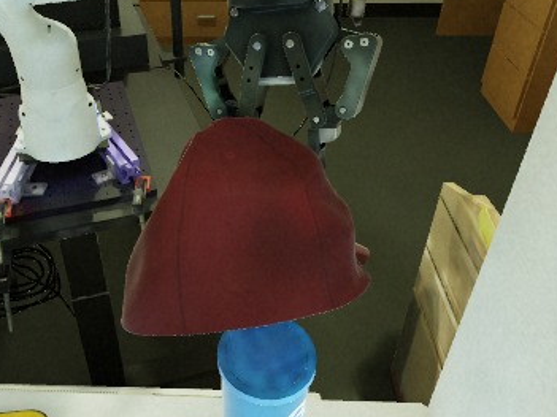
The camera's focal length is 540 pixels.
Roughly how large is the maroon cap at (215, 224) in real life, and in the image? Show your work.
True size: about 13.6 cm
Edge pixels: (140, 234), (348, 209)
Size in the image = sqrt((348 - 140)^2 + (234 - 209)^2) = 209 px
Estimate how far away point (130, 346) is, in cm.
158.5
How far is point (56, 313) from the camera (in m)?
1.69
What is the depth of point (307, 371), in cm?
41.9
